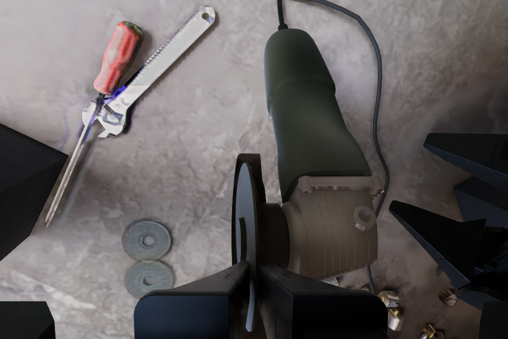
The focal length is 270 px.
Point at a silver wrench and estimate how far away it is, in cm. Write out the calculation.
Position in the image: (189, 37)
Edge pixels: (103, 126), (205, 5)
Apparent span = √((205 − 103)² + (126 − 5)²) = 158 px
Real span ≈ 20.7 cm
Depth = focal length × real span ÷ apparent span = 270 × 20.7 ÷ 158 = 35.4 cm
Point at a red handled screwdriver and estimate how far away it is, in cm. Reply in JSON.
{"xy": [132, 37], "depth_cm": 33.2}
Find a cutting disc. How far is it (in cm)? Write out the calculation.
Position in the image: (158, 233)
Edge pixels: (121, 240), (174, 238)
Apparent span = √((174 − 121)² + (240 − 238)²) = 53 px
Real span ≈ 7.9 cm
Depth = focal length × real span ÷ apparent span = 270 × 7.9 ÷ 53 = 40.2 cm
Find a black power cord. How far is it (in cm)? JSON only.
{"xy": [374, 43], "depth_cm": 37.4}
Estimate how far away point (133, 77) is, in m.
0.36
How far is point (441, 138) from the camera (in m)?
0.17
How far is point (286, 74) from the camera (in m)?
0.25
